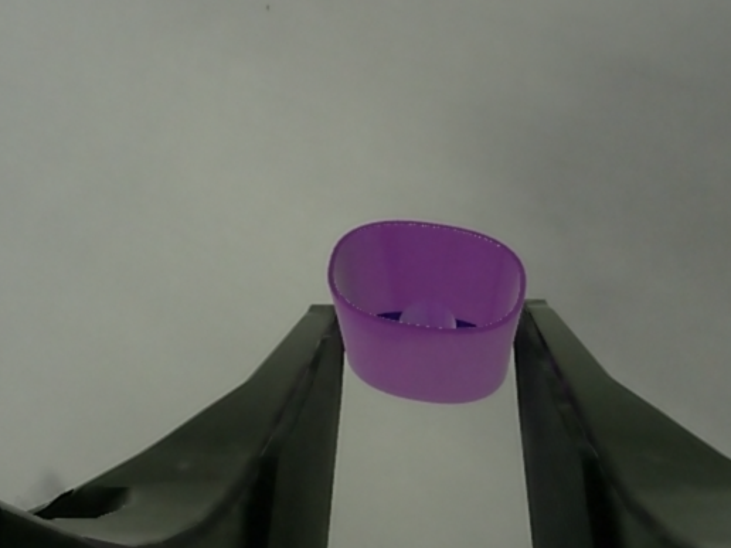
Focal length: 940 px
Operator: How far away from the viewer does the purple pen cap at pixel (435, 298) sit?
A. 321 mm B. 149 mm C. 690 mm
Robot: B.
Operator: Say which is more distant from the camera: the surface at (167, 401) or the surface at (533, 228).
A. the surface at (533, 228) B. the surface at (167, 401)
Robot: B.
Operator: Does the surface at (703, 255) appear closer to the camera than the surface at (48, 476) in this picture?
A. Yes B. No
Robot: A.
